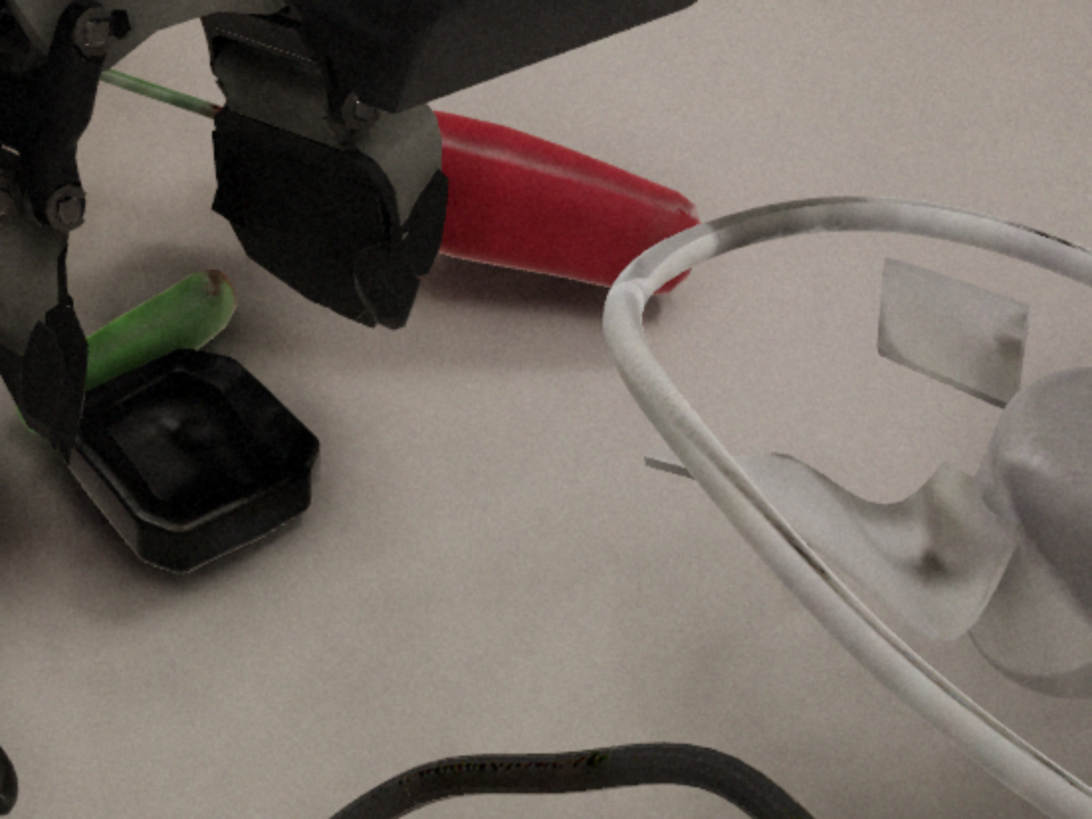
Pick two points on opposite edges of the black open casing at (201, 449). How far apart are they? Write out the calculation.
True size: about 4.4 cm
Edges: (95, 503), (287, 407)
Apparent size = sqrt((287 - 95)^2 + (503 - 407)^2) = 215 px
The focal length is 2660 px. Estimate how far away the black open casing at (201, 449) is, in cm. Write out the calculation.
Depth = focal length * true size / apparent size = 2660 * 4.4 / 215 = 54.4 cm
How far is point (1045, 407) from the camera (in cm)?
39.4
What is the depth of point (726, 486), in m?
0.354
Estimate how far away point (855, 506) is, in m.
0.400
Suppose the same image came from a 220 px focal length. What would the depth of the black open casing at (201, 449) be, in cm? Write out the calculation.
Depth = focal length * true size / apparent size = 220 * 4.4 / 215 = 4.5 cm
